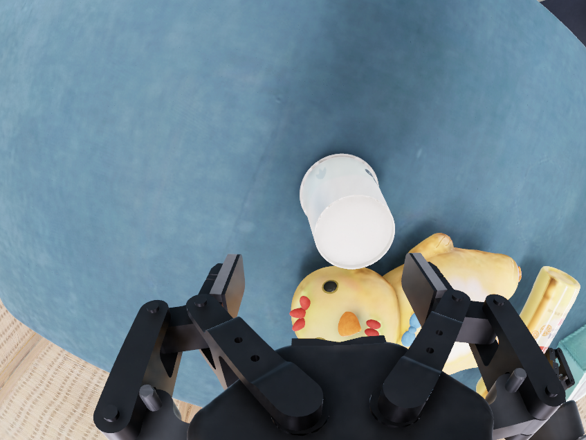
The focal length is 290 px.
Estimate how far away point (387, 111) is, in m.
0.232
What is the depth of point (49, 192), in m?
0.255
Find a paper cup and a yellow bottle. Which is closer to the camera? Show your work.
Paper cup: at (339, 218), depth ≈ 18.0 cm
Yellow bottle: at (551, 309), depth ≈ 21.8 cm
Depths: 18.0 < 21.8
Closer: paper cup
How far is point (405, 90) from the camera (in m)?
0.224
